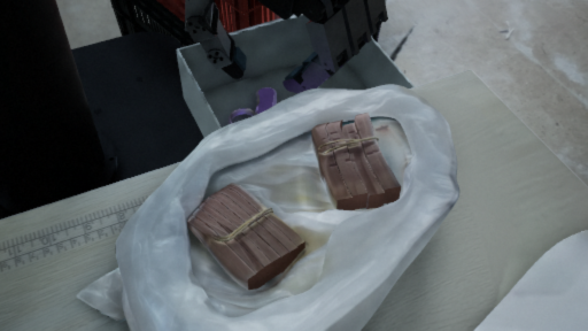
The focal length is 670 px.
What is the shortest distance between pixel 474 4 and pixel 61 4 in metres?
1.26

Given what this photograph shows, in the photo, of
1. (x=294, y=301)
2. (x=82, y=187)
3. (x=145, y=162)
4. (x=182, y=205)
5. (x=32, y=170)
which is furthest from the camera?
(x=145, y=162)

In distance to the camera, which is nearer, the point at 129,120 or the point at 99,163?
the point at 99,163

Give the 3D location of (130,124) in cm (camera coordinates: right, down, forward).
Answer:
(-27.5, -6.8, 111.7)

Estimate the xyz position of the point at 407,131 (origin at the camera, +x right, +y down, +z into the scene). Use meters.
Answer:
(0.088, -0.026, 0.519)

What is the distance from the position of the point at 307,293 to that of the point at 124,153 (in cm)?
73.7

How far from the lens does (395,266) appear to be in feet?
1.30

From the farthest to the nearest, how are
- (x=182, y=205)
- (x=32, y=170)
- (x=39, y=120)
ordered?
(x=32, y=170)
(x=39, y=120)
(x=182, y=205)

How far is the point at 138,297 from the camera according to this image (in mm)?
408

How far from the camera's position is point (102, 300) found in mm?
448

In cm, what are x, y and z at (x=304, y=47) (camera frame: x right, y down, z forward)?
(1.3, -13.8, 78.0)

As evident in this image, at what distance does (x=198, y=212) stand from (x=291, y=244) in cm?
6.8

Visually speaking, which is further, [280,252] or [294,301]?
[280,252]

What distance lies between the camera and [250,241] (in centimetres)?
44.2

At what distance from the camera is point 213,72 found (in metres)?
0.75

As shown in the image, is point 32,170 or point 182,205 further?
point 32,170

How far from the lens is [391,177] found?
47.5 centimetres

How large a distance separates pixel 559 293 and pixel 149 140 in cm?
77.8

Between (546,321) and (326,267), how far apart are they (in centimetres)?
15.1

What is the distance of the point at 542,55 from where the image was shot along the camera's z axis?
73.70 inches

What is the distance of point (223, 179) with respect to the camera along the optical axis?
19.49 inches

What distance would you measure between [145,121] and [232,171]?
2.154 feet

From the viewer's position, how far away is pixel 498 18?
1985 millimetres
